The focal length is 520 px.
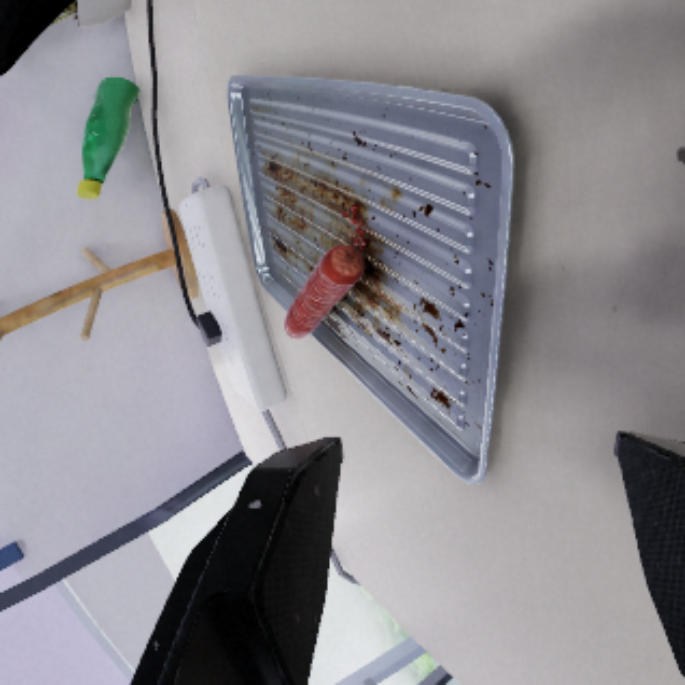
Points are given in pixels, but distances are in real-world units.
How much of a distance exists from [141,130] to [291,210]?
518 millimetres

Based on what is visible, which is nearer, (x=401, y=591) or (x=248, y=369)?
(x=401, y=591)

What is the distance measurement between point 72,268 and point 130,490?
0.33 metres

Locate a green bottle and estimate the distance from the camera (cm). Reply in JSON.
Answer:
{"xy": [104, 130], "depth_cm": 55.2}

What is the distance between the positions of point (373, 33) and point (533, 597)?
0.23 meters

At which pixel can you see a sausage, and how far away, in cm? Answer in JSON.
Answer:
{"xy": [337, 268], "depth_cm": 19.7}

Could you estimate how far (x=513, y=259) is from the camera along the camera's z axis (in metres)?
0.14

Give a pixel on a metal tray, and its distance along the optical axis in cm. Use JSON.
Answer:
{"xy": [414, 281], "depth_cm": 17.8}

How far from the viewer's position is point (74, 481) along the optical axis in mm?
674

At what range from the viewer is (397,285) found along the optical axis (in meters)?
0.19

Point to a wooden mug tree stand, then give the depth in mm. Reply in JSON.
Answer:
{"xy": [108, 278], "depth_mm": 594}

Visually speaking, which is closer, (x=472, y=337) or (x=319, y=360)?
(x=472, y=337)

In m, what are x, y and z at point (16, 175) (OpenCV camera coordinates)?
(-0.440, -0.230, 0.580)

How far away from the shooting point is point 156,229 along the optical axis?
0.68 meters

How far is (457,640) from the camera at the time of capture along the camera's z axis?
0.931 ft

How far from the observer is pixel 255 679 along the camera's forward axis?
0.06 metres

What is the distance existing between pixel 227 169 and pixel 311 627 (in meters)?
0.33

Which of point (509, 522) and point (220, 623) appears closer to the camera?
point (220, 623)

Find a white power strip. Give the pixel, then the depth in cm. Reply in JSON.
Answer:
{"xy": [231, 261], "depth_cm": 36.3}

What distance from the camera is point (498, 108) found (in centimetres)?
12.2

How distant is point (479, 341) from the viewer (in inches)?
6.26

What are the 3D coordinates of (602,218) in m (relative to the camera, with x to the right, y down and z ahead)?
(0.058, -0.030, 0.105)
